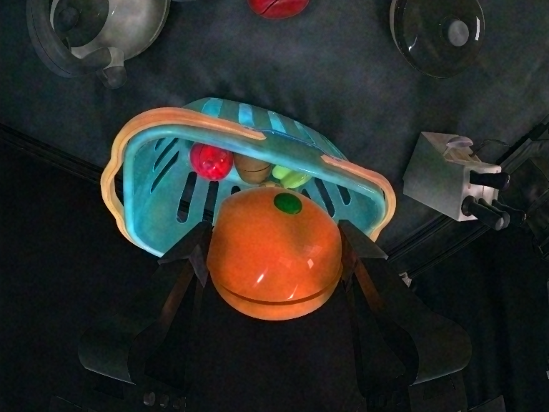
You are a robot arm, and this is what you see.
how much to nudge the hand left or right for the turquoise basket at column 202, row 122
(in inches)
1.8 in left, approximately.
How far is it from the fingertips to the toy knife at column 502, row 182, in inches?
The gap is 8.8 in.
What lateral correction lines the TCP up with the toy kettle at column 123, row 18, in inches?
Around 4.8 in left.
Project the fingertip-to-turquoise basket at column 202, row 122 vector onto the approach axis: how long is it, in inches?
2.7 in or so.
